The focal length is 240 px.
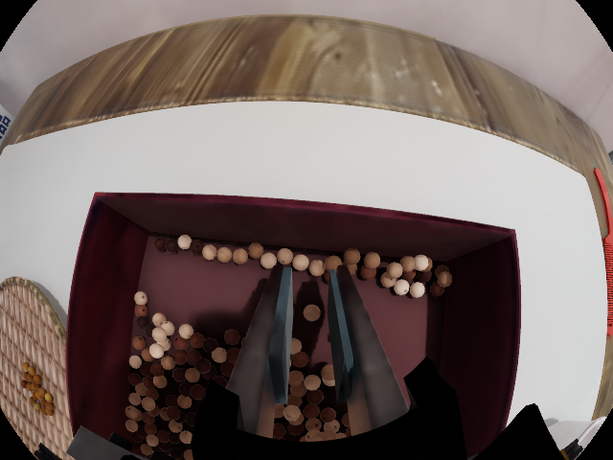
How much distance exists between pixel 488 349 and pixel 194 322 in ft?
0.452

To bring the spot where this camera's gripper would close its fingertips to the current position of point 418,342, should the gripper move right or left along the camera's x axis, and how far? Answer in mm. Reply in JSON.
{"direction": "right", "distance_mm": 56}

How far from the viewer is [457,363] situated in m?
0.089

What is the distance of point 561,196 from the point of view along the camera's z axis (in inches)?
5.24

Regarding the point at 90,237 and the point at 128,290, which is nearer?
the point at 90,237

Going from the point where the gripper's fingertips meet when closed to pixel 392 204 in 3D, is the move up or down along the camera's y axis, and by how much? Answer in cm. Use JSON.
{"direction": "up", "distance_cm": 3.8}

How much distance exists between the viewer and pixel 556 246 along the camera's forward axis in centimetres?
12.0

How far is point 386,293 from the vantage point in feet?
0.378

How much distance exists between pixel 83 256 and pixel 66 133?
8.05 inches

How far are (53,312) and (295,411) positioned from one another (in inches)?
6.48

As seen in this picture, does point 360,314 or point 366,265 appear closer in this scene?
point 360,314

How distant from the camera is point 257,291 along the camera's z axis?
116 mm

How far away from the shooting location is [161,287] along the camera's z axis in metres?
0.116

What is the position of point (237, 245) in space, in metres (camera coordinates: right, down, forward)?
(-0.036, 0.008, 0.123)

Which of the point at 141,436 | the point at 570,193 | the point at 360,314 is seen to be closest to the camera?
the point at 360,314

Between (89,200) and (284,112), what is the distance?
0.530 feet

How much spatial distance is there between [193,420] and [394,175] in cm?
17.6

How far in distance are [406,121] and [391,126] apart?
15 mm

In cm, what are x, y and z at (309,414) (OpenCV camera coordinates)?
(0.2, 8.5, 9.0)

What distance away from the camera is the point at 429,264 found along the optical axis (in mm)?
106

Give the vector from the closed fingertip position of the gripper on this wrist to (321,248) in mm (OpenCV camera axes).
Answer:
(6, -14, 29)

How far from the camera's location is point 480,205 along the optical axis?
13.1cm

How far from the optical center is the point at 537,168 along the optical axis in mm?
141

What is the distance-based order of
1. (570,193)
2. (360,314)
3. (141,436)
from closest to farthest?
(360,314), (141,436), (570,193)

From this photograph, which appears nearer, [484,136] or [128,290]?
[128,290]

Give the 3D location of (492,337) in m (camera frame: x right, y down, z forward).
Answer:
(0.075, 0.043, 0.071)

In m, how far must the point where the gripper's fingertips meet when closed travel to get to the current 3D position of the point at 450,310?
0.076
